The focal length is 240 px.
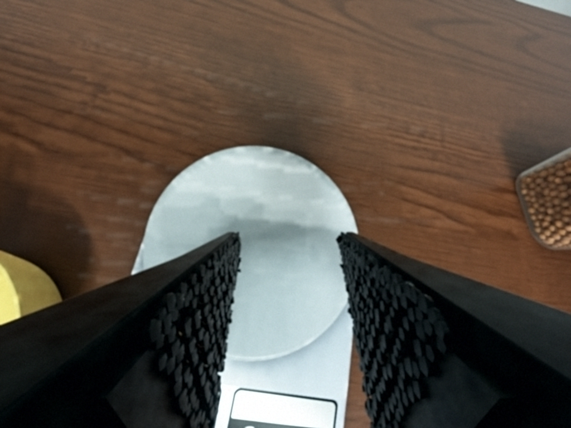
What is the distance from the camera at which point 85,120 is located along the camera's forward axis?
0.196 meters

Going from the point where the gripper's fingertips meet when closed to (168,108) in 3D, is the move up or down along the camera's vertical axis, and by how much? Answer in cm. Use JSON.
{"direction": "up", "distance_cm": 10.4}

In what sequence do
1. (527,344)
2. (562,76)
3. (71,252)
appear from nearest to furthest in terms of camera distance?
1. (527,344)
2. (71,252)
3. (562,76)

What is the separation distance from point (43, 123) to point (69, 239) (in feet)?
0.330

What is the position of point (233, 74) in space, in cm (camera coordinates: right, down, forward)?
(-5.0, -13.5, 22.9)

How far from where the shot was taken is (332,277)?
0.154 metres

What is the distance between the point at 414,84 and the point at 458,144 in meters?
0.081

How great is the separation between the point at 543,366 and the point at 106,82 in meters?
0.291

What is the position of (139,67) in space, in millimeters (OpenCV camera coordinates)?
(-133, -134, 217)

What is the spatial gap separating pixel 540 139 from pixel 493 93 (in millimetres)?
72

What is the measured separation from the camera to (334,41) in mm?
259

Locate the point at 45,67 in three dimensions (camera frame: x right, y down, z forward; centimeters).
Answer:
(-20.7, -12.6, 20.4)

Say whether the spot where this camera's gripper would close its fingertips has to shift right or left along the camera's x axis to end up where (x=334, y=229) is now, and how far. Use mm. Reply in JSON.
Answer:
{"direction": "right", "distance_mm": 32}

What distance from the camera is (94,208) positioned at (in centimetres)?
17.9

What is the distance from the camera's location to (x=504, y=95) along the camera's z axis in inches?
10.82

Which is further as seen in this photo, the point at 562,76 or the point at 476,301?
the point at 562,76

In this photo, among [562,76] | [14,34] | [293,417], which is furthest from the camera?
[562,76]

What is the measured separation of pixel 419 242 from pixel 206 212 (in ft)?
0.591

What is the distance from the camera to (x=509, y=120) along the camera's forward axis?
0.870 feet

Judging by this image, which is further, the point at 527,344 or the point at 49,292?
the point at 49,292

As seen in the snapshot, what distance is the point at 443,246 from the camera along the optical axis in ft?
0.696

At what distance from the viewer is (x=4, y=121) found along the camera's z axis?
7.35 inches

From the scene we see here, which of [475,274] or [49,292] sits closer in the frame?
[49,292]

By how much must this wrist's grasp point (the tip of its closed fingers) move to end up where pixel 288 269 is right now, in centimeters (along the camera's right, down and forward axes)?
(0.0, 2.5, 5.2)

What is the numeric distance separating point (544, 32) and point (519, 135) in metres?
0.189

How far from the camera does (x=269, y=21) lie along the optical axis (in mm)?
254

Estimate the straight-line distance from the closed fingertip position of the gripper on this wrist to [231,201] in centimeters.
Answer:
7.2
